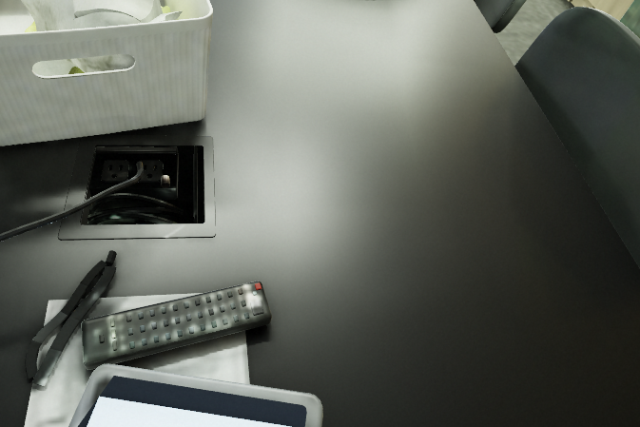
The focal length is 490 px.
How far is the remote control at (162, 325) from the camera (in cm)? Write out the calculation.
Real size: about 17.3 cm
Edges: (82, 346), (267, 299)
Size in the image = sqrt((267 - 82)^2 + (346 - 299)^2) = 191 px
Depth = focal length * real size / size in the image = 490 * 17.3 / 191 = 44.4 cm
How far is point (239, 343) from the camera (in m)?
0.482
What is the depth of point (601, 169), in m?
0.751
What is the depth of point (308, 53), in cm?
80.6
